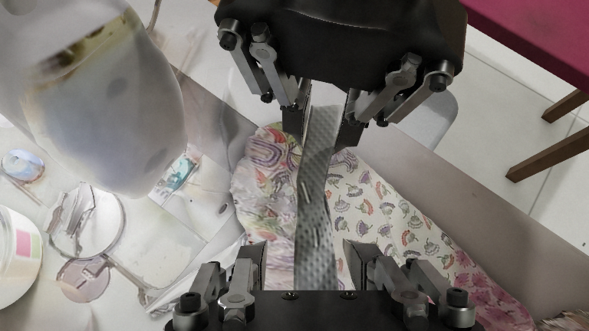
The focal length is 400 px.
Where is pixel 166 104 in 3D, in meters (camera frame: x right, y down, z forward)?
(-0.070, -0.033, 0.219)

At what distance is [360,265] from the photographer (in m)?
0.179

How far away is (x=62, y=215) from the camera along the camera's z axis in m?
0.357

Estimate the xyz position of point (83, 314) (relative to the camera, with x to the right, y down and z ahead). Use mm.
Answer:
(-179, 126, 342)

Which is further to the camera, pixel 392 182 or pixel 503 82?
pixel 503 82

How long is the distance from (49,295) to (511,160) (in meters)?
1.256

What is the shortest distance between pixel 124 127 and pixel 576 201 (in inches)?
54.18

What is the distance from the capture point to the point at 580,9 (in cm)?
77.7

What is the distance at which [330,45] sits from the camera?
0.149m

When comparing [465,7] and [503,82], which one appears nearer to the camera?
[465,7]

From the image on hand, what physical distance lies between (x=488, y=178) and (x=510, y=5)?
0.589 m

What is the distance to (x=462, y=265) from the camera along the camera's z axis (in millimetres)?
357

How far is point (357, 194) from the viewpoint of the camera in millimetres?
352

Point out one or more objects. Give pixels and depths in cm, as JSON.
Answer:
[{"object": "grey textured strip", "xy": [315, 159], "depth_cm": 25.2}]

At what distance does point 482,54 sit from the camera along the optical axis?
135.1 centimetres

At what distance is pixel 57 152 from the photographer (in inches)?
7.32

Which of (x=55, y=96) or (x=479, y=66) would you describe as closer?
(x=55, y=96)

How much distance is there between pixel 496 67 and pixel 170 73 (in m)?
1.371
